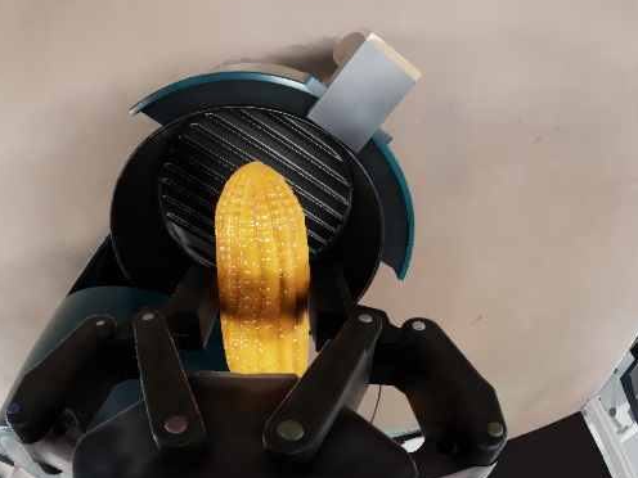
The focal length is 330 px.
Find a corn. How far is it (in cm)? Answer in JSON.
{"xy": [260, 203], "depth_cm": 12.3}
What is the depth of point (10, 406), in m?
0.063
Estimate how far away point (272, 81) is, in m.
0.151
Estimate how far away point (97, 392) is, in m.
0.098
